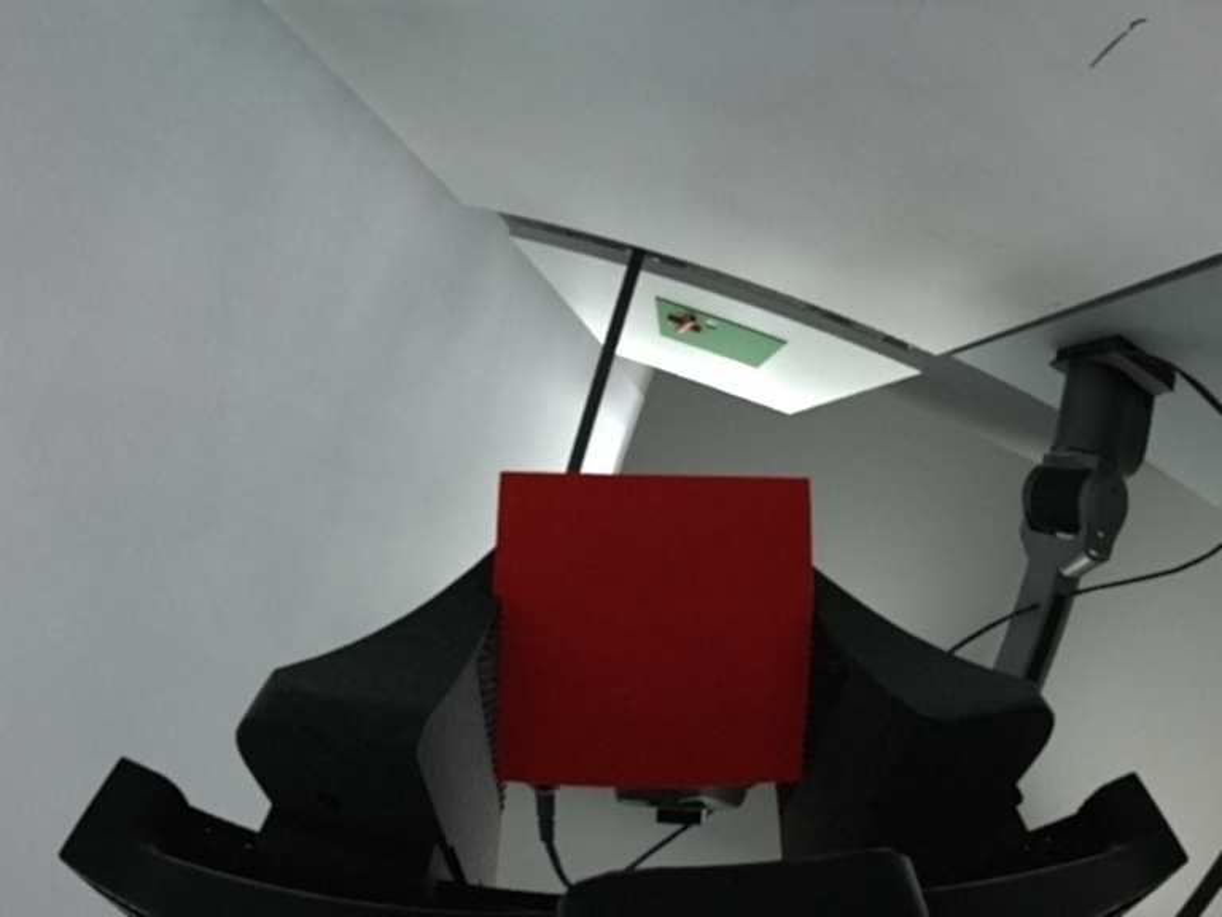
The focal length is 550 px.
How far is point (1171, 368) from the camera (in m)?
0.263
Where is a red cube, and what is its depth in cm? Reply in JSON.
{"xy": [602, 647], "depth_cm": 7.8}
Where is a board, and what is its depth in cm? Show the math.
Position in the image: (753, 352)
Edges: (657, 314), (773, 355)
Size in the image = √((773 − 657)² + (355 − 314)²) = 123 px
Physical size ≈ 21.0 cm
Distance = focal length × physical size / size in the image = 550 × 21.0 / 123 = 93.9 cm
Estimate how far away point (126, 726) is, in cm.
30.5
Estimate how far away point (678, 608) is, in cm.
7.9
